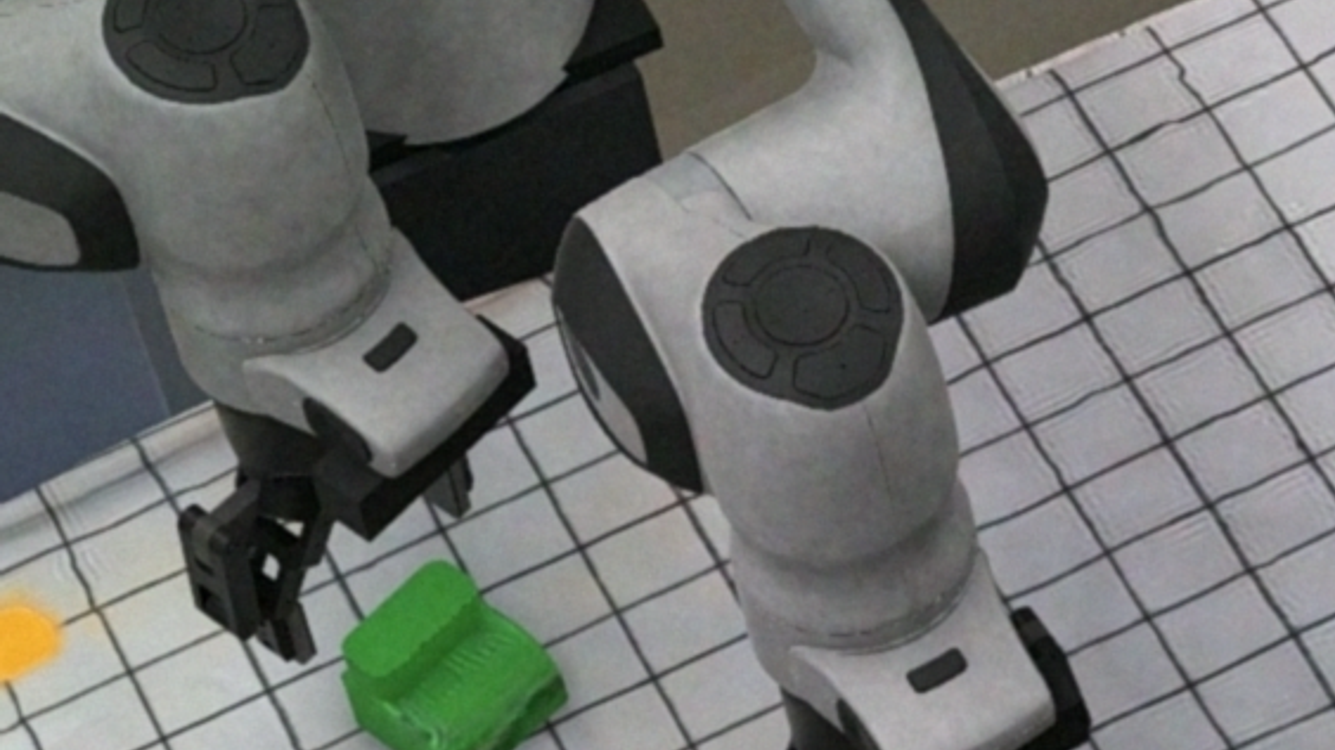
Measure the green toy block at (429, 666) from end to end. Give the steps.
Physical span ≈ 8.0 cm
Endpoints: (373, 610), (513, 749)
Apparent span = sqrt((513 - 373)^2 + (749 - 610)^2) = 197 px
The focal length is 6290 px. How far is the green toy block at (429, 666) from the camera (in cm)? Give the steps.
Depth = focal length * physical span / apparent span = 6290 * 8.0 / 197 = 255.4 cm
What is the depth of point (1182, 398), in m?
2.62
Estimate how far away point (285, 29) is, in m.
2.19
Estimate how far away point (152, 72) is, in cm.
217.7
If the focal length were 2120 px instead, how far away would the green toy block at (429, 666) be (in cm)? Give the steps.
Depth = focal length * physical span / apparent span = 2120 * 8.0 / 197 = 86.1 cm
